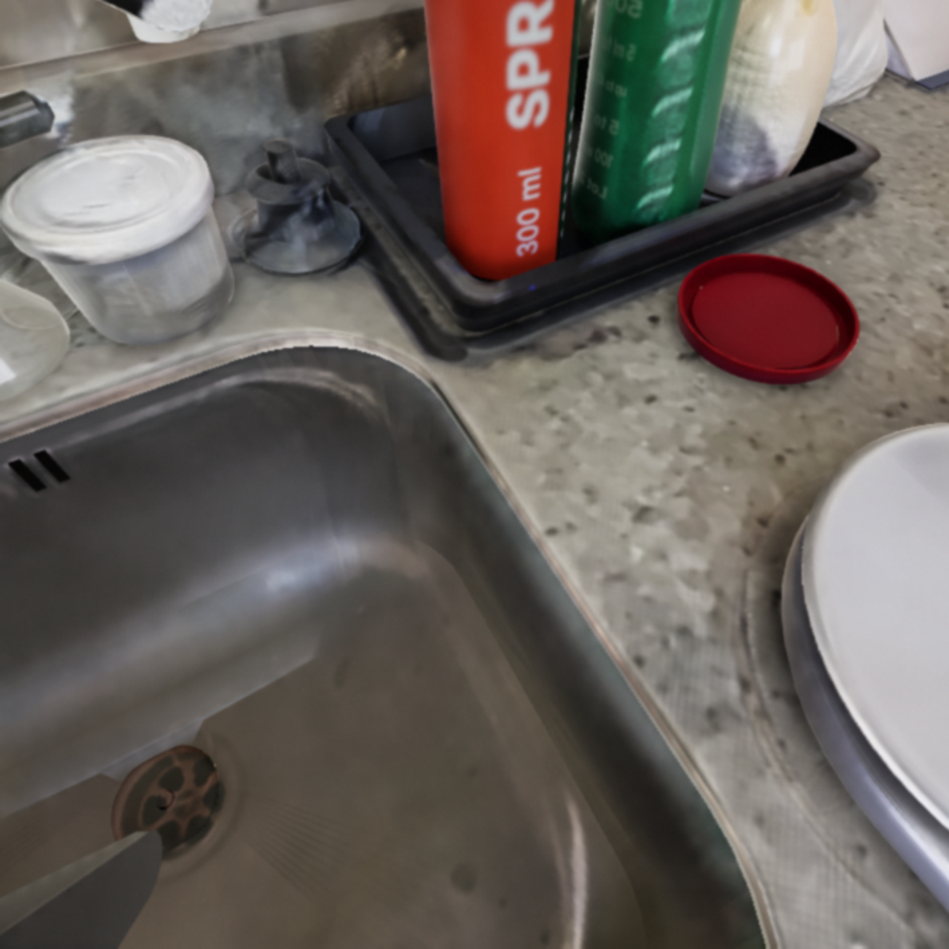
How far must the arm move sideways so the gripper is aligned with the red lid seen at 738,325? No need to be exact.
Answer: Right: 10 cm
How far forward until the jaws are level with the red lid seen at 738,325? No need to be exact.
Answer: ~21 cm
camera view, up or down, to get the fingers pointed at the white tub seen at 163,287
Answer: Up
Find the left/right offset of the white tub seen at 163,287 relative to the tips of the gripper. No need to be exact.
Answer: Left: 15 cm
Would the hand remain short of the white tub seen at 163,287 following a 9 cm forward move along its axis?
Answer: Yes
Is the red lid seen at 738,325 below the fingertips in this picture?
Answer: No
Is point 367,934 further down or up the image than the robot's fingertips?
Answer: Down
